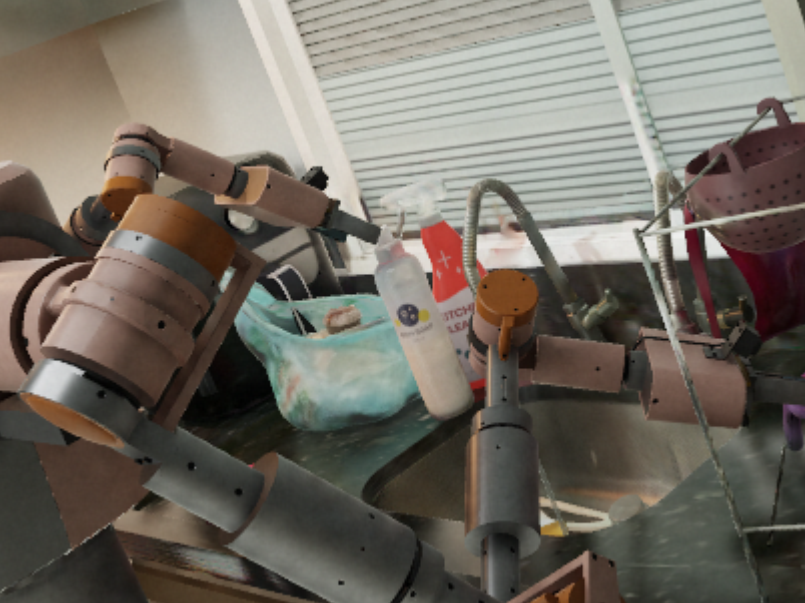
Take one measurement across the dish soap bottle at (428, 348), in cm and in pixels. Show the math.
True span ≈ 21.5 cm
Edges: (393, 260), (456, 416)
Span in the image = √((456 - 393)² + (416 - 260)²) = 168 px
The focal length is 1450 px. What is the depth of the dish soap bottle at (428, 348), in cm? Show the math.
Depth = focal length · true span / span in the image = 1450 · 21.5 / 168 = 185.6 cm
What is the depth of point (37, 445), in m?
1.12
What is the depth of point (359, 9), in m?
2.05
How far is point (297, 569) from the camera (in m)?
0.93
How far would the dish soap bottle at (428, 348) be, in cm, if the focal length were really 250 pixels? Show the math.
Depth = focal length · true span / span in the image = 250 · 21.5 / 168 = 32.0 cm
